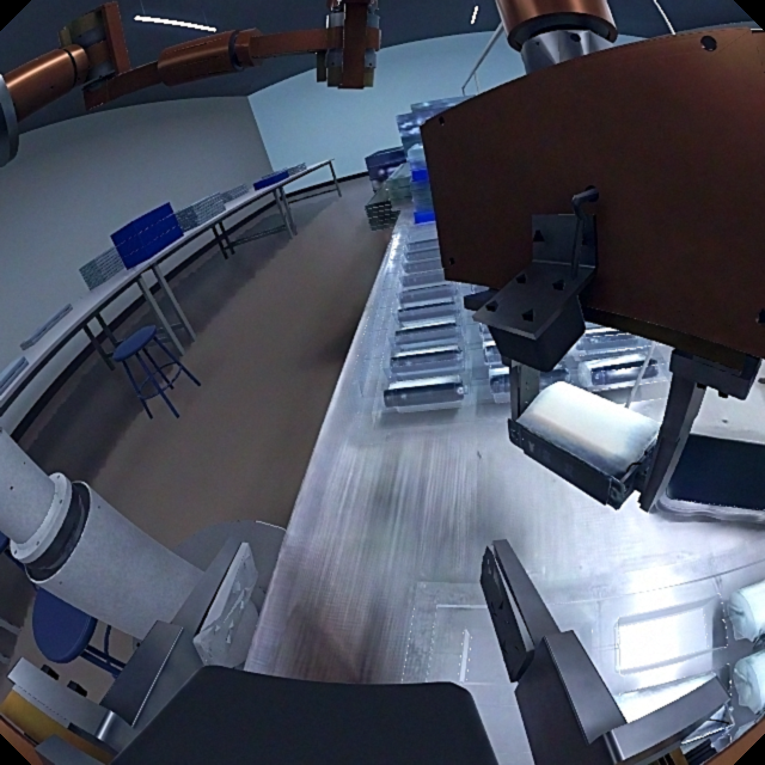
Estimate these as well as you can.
Judging by eye, the white rounded block at pixel column 579, row 436 is 145 millimetres from the camera.
The lateral and vertical move bringing the gripper in line with the white rounded block at pixel column 579, row 436 is 94 millimetres to the right and 16 millimetres up.
Relative to where the gripper currently aims, pixel column 514, row 393 lies 73 millimetres to the right and 27 millimetres up.
Relative to where the gripper currently aims, pixel column 628, row 297 lies 78 millimetres to the right and 79 millimetres up.
Compared with the jaws, pixel column 561, row 265 is off to the right.
To be level with pixel column 628, row 297, the gripper must still advance 13 millimetres.
Only counting the approach direction, pixel column 514, row 393 is forward of the fingertip plane by 91 millimetres.
The axial distance from the jaws to pixel column 561, row 265 is 32 millimetres.
